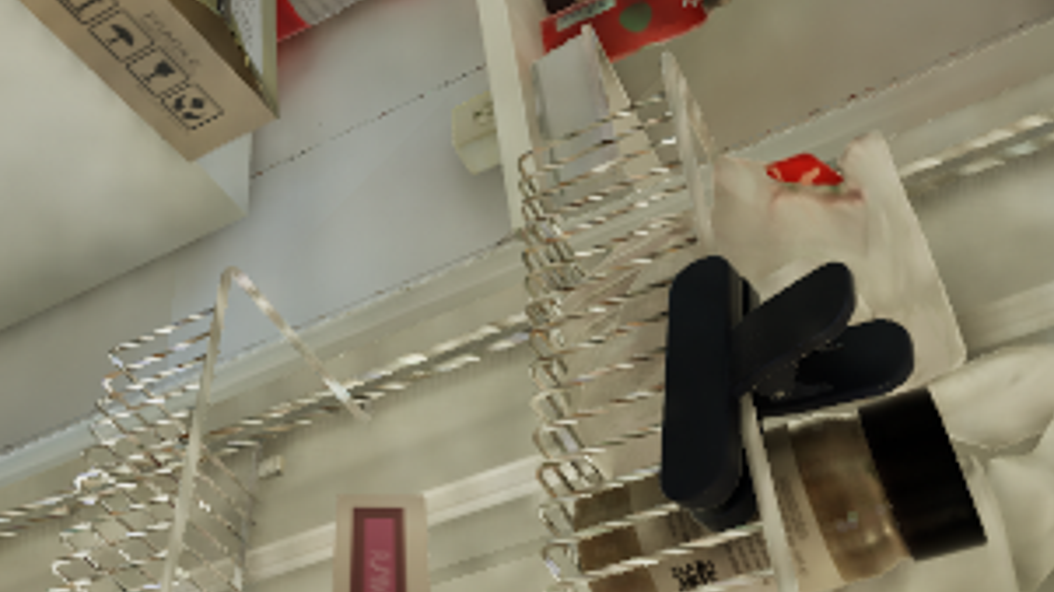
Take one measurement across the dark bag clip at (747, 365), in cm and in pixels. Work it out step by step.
Real span ≈ 6.4 cm
Edge pixels: (662, 441), (852, 273)
Span in the image = √((852 - 662)² + (441 - 273)²) = 254 px
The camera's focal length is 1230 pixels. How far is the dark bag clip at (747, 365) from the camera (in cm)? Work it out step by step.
Depth = focal length · real span / span in the image = 1230 · 6.4 / 254 = 31.0 cm
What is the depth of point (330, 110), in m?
1.387
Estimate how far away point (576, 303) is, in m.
0.430
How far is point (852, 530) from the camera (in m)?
0.315
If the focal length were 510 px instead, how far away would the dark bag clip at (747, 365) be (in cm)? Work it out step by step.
Depth = focal length · real span / span in the image = 510 · 6.4 / 254 = 12.9 cm
